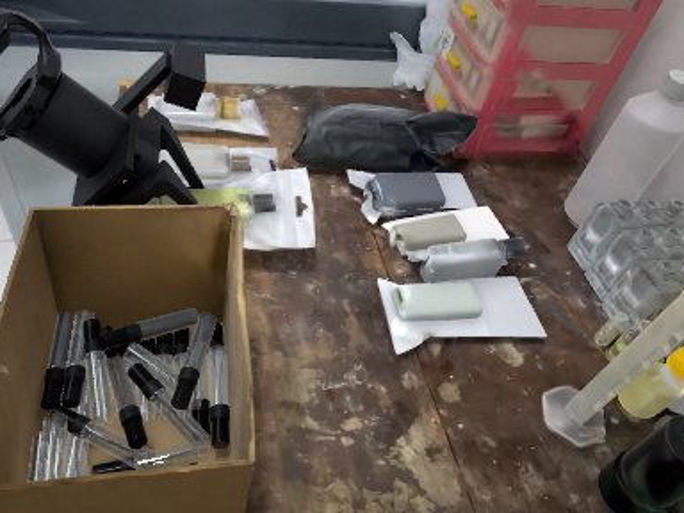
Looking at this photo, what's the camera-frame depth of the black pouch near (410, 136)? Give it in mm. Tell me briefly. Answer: Close to 589mm.
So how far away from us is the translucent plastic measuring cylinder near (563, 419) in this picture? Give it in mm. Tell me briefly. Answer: Estimated at 440mm.
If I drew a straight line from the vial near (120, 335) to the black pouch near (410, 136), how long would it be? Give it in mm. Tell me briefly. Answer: They're about 354mm apart.
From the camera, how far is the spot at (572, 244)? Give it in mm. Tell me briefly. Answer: The spot at (572, 244) sits about 571mm away.
